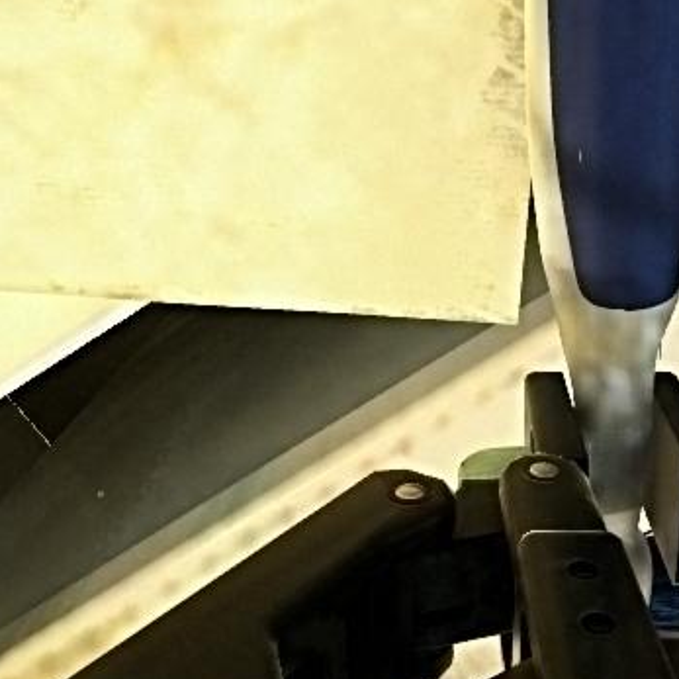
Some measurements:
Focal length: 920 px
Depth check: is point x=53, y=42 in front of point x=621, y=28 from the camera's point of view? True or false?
false
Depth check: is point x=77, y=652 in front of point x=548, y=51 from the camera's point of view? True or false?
false
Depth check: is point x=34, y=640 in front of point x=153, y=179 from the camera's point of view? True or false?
false
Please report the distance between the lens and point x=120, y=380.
100.2 cm
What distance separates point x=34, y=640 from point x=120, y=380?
59.7 cm
